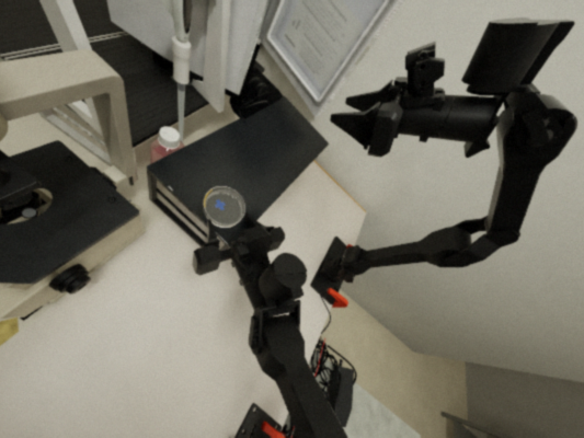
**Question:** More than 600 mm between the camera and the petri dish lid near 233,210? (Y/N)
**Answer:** N

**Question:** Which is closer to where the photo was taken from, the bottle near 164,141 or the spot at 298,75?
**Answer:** The bottle near 164,141

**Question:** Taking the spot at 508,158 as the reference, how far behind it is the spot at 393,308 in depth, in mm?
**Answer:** ~1282 mm

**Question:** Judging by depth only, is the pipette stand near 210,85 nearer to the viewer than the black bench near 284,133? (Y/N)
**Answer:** Y

